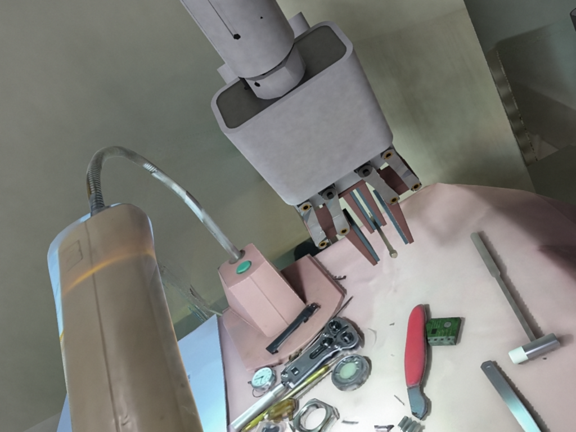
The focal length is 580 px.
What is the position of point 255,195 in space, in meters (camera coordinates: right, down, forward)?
(-0.065, -0.040, 1.137)

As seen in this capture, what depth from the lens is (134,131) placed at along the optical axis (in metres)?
1.060

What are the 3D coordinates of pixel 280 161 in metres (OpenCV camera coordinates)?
(-0.004, -0.033, 0.346)

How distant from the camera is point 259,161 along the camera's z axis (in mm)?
342

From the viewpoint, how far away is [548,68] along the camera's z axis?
1032 millimetres

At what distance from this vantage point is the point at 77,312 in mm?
319

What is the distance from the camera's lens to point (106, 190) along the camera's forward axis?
111.9 cm

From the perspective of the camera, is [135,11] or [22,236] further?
[22,236]

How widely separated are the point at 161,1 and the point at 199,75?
13.4 centimetres

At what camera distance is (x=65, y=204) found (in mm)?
1130

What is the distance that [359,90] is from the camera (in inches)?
12.95

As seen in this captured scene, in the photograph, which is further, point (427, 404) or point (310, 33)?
point (427, 404)

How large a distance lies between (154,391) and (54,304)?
110.1cm

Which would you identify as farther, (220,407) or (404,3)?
(404,3)

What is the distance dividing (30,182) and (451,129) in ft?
2.614

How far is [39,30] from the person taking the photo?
3.159 feet

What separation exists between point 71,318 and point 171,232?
86.3 centimetres
